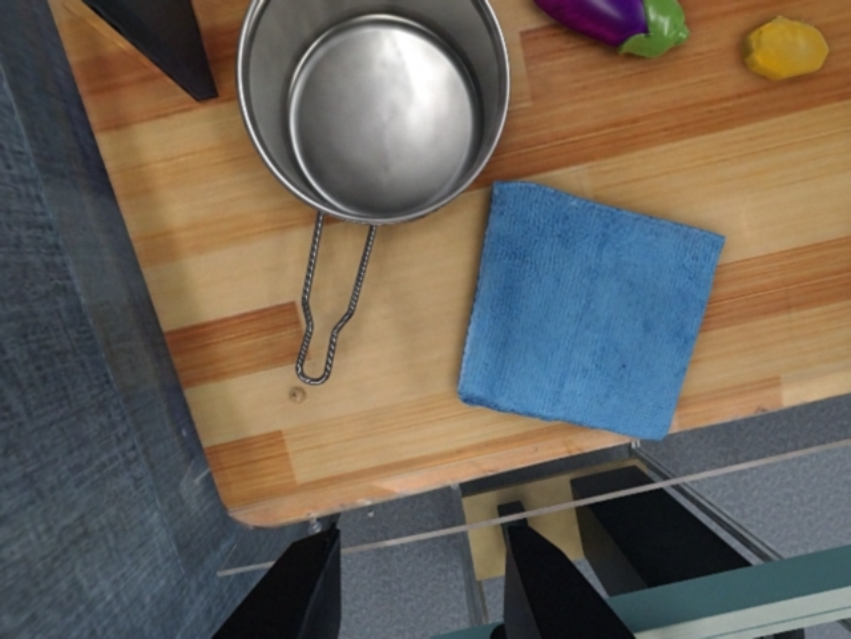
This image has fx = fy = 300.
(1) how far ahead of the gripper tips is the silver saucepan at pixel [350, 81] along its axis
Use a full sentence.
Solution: Along where the gripper points, the separation between its tips and the silver saucepan at pixel [350, 81] is 8.2 cm.
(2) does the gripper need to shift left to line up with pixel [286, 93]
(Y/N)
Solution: Y
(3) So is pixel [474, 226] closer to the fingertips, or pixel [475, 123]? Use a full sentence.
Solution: Looking at pixel [474, 226] and pixel [475, 123], the one closer to the robot's fingers is pixel [474, 226].
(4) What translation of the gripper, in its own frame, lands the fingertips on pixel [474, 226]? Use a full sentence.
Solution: In the gripper frame, the offset from the fingertips to pixel [474, 226] is 2.3 cm to the right, 9.3 cm up and 8.3 cm forward.
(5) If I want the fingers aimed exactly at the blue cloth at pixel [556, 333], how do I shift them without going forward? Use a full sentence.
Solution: Relative to where the gripper currently aims, the blue cloth at pixel [556, 333] lies 6.1 cm to the right and 4.4 cm up.
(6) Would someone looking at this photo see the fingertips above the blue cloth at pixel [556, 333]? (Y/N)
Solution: N.
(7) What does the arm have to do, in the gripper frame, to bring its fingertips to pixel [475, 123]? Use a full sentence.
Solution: In the gripper frame, the offset from the fingertips to pixel [475, 123] is 2.2 cm to the right, 13.8 cm up and 8.2 cm forward.
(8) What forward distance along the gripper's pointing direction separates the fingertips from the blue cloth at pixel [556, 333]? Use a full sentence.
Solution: Ignoring sideways offset, the blue cloth at pixel [556, 333] is ahead of the fingertips along the gripper's pointing direction by 7.7 cm.
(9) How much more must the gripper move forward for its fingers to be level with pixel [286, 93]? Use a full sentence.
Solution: Measured along the approach axis, the fingertips are short of pixel [286, 93] by 7.9 cm.
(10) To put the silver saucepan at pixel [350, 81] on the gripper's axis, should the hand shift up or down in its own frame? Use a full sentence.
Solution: In the end effector's frame, pointing straight at the silver saucepan at pixel [350, 81] requires the gripper to move up.
